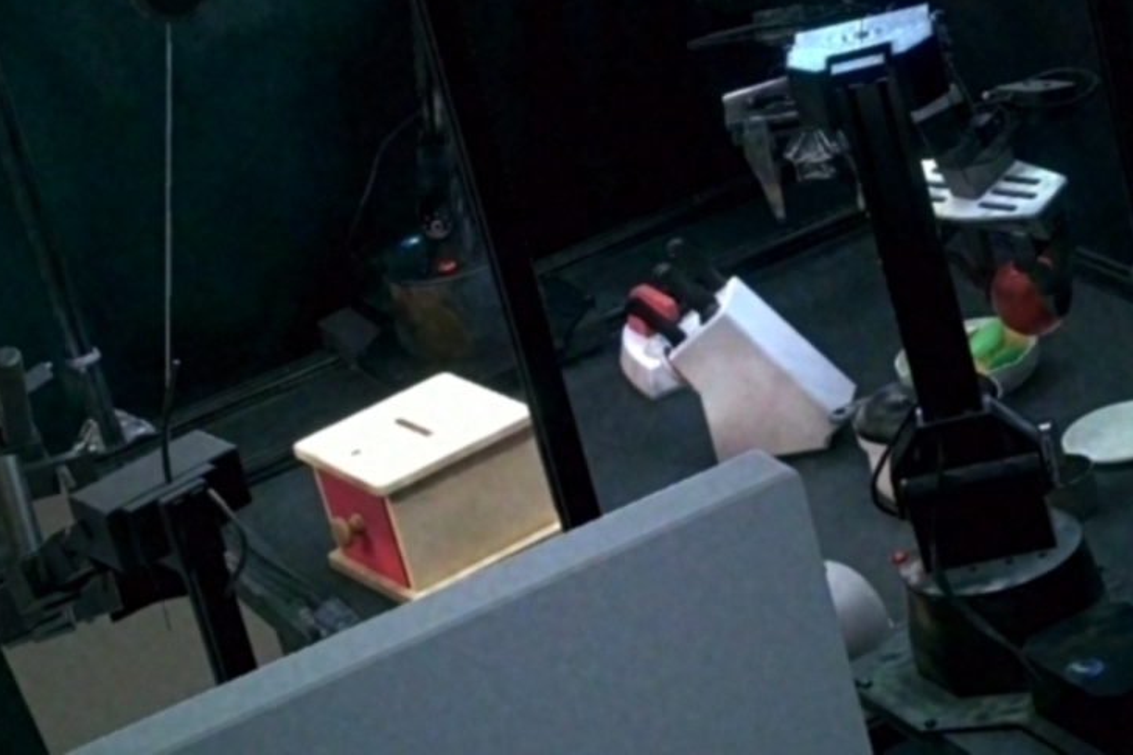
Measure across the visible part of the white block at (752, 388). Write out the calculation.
Physical span ≈ 11.1 cm
Edge pixels: (710, 434), (801, 335)
Span in the image = sqrt((801 - 710)^2 + (434 - 335)^2) = 134 px
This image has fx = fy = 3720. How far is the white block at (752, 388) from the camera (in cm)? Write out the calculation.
Distance = focal length * physical span / span in the image = 3720 * 11.1 / 134 = 308.1 cm
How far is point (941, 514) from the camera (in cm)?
244.6
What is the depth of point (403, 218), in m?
3.48
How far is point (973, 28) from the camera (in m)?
3.21
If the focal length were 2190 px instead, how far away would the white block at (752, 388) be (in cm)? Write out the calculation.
Distance = focal length * physical span / span in the image = 2190 * 11.1 / 134 = 181.4 cm
